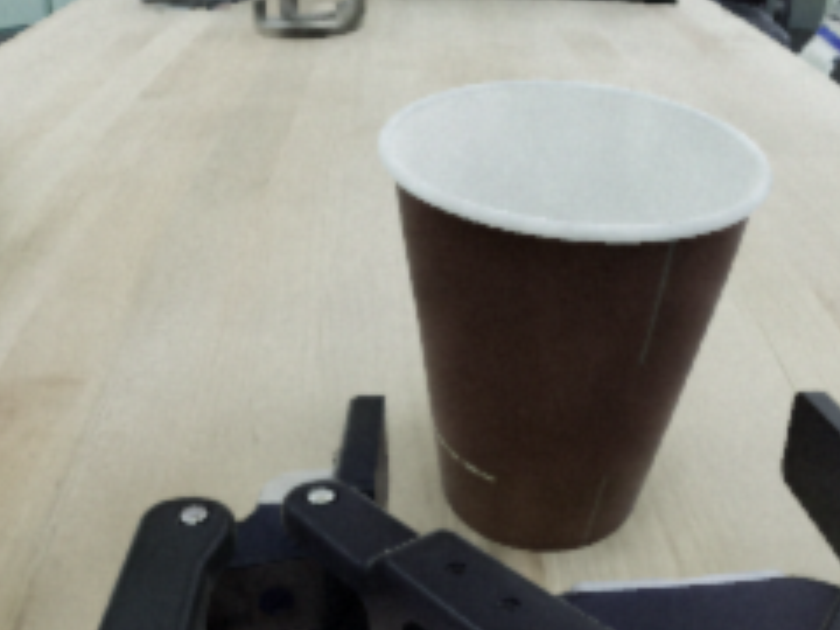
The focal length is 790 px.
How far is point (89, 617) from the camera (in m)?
0.183
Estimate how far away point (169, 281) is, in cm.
32.2
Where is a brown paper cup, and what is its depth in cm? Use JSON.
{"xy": [568, 239], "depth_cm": 14.3}
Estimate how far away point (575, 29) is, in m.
0.712
